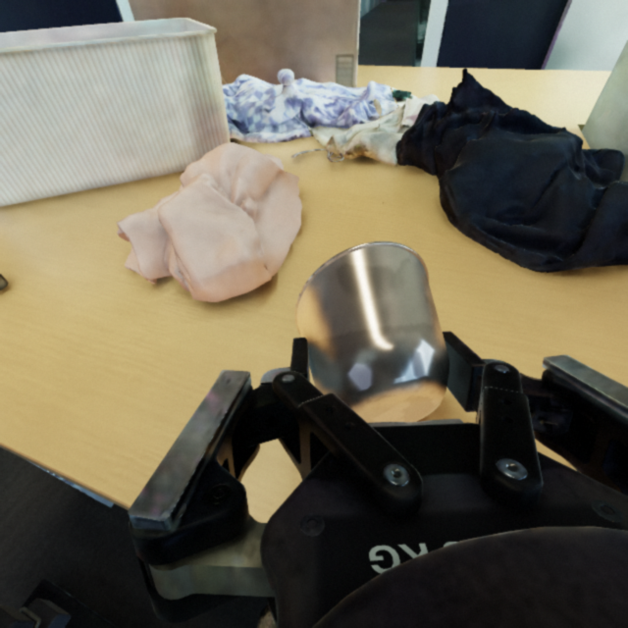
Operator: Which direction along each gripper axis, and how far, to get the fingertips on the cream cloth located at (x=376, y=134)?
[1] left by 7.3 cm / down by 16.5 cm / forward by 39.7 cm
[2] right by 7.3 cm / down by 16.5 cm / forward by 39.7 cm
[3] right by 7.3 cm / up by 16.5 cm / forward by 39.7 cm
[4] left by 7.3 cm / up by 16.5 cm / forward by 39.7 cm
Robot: 3
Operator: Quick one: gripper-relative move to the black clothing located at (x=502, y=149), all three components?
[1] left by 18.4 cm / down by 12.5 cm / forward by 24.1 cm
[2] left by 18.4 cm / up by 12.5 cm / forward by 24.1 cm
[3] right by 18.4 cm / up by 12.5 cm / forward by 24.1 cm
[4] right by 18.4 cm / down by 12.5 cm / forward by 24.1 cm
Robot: 3
